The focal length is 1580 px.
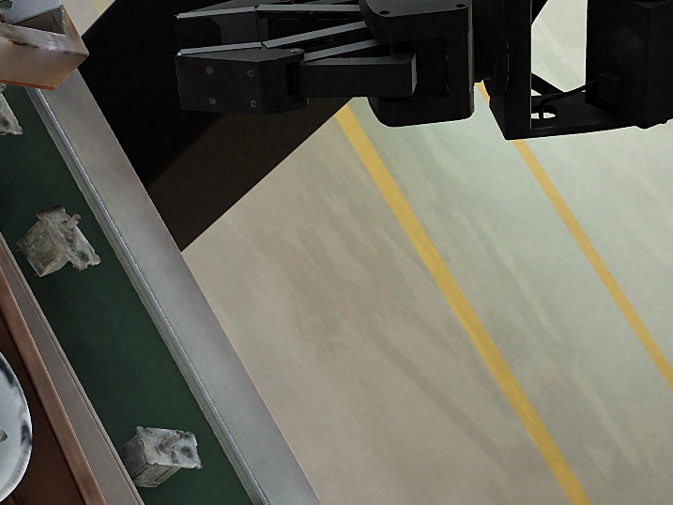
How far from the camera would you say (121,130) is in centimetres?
134.7

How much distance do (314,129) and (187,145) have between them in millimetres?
155

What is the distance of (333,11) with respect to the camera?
73.9 cm

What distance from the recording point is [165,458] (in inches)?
33.97

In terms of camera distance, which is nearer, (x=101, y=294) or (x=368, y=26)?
(x=368, y=26)

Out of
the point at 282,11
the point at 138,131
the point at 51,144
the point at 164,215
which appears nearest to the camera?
the point at 282,11

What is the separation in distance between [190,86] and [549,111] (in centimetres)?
18.1

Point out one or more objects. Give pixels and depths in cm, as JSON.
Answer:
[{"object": "small grey component", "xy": [44, 253], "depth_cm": 91.6}]

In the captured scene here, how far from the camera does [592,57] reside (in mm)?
754

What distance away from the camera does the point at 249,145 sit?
54.57 inches

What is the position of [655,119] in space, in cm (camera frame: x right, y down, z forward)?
(15.1, -6.3, 74.3)

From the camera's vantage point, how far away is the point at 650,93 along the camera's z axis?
73.4 cm

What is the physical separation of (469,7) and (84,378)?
0.343 m

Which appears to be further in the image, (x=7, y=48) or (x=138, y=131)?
(x=138, y=131)

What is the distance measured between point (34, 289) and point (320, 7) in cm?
28.0

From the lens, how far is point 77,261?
909mm

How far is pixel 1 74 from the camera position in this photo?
0.821 m

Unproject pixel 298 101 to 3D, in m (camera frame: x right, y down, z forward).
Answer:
(-0.017, -0.067, 0.705)
